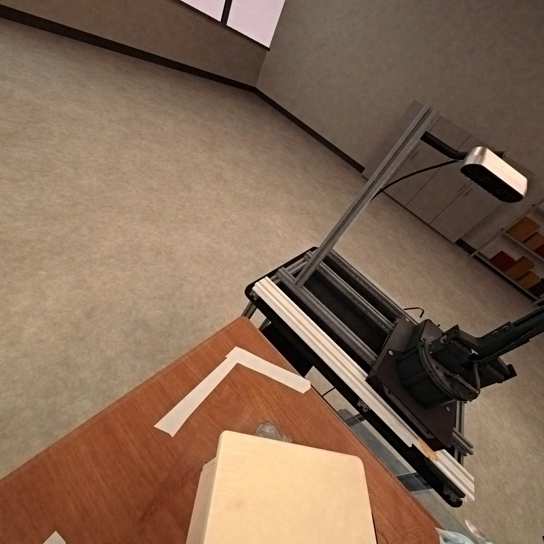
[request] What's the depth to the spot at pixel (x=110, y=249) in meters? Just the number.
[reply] 1.21
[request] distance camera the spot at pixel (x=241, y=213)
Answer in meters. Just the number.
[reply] 1.92
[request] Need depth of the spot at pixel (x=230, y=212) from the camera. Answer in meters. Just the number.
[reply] 1.86
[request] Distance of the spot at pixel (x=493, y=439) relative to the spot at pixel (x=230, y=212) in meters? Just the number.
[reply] 2.15
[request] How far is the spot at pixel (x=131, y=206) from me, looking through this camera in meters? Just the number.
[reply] 1.46
